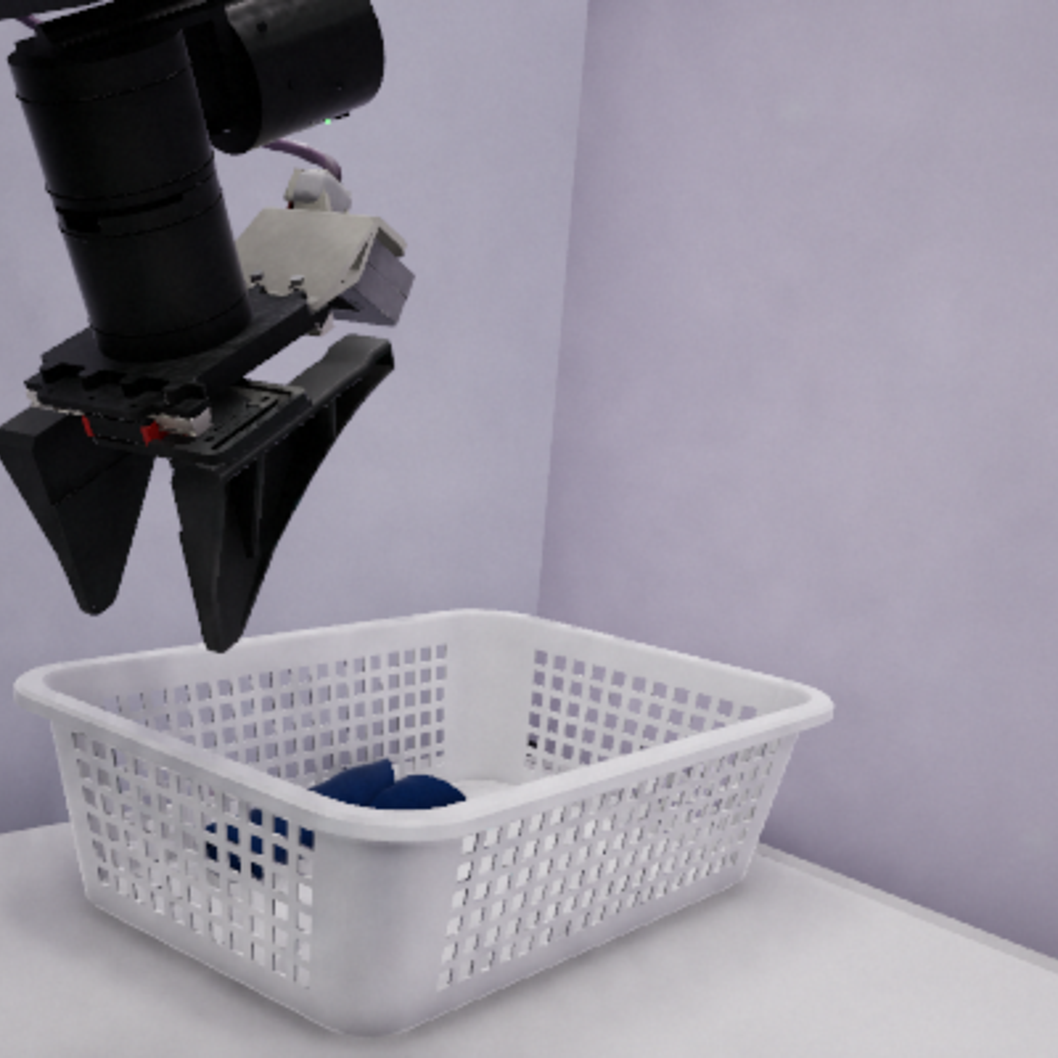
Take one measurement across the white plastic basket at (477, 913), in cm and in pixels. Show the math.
True size ≈ 36.8 cm
Edge pixels: (79, 868), (782, 773)
Size in pixels = √((782 − 79)² + (868 − 773)²) = 709 px
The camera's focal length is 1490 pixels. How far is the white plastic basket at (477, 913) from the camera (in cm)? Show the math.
Distance = focal length × true size ÷ size in pixels = 1490 × 36.8 ÷ 709 = 77.3 cm
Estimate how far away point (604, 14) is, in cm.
99.3
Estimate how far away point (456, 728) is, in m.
0.916
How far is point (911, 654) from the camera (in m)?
0.833
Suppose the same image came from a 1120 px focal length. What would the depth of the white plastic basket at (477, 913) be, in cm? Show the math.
Distance = focal length × true size ÷ size in pixels = 1120 × 36.8 ÷ 709 = 58.1 cm
